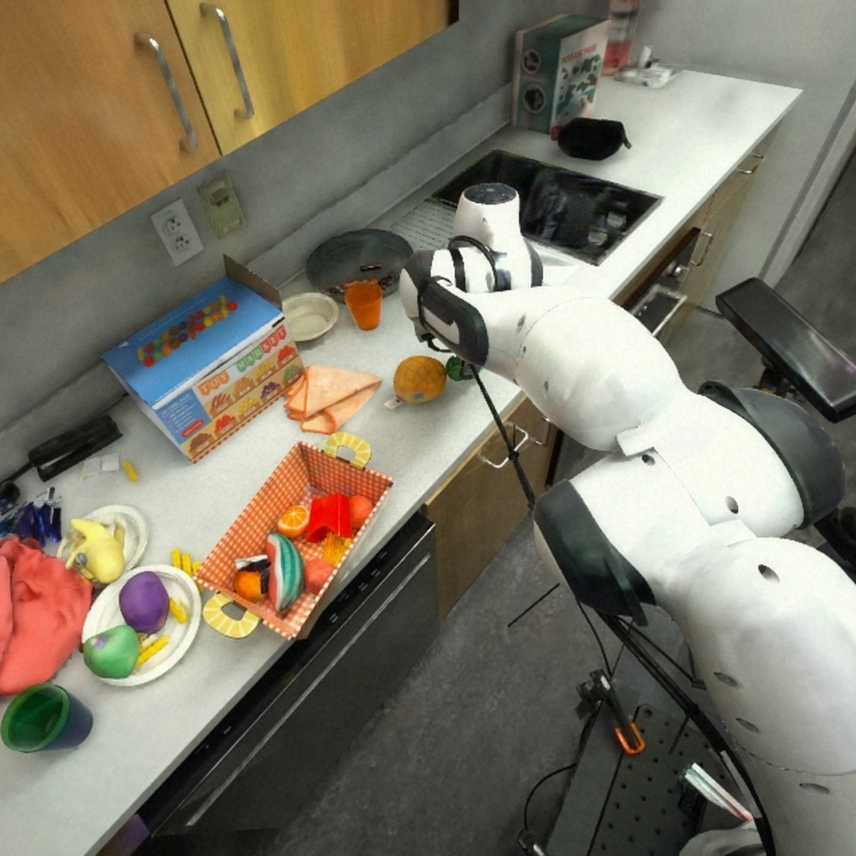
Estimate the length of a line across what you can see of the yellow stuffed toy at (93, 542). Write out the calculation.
True size ≈ 9.0 cm
Edge pixels: (92, 578), (94, 521)
Apparent size = √((94 − 92)² + (578 − 521)²) = 57 px
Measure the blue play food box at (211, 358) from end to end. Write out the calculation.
True size ≈ 30.5 cm
Edge pixels: (145, 413), (282, 301)
Apparent size = √((282 − 145)² + (413 − 301)²) = 177 px
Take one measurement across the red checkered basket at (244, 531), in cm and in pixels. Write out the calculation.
True size ≈ 33.0 cm
Edge pixels: (226, 636), (371, 449)
Apparent size = √((371 − 226)² + (636 − 449)²) = 237 px
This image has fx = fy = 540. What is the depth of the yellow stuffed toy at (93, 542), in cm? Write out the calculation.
Depth = focal length × true size / apparent size = 540 × 9.0 / 57 = 85.3 cm
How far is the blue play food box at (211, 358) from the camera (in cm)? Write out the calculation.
Depth = focal length × true size / apparent size = 540 × 30.5 / 177 = 93.1 cm
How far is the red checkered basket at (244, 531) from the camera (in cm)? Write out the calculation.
Depth = focal length × true size / apparent size = 540 × 33.0 / 237 = 75.2 cm
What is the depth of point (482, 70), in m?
1.45
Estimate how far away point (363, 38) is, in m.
0.71
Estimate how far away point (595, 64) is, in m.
1.46
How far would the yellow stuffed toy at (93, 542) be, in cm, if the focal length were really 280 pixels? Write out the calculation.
Depth = focal length × true size / apparent size = 280 × 9.0 / 57 = 44.2 cm
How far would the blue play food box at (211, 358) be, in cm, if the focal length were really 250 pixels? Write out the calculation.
Depth = focal length × true size / apparent size = 250 × 30.5 / 177 = 43.1 cm
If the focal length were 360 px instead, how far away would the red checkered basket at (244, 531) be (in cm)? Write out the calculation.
Depth = focal length × true size / apparent size = 360 × 33.0 / 237 = 50.1 cm
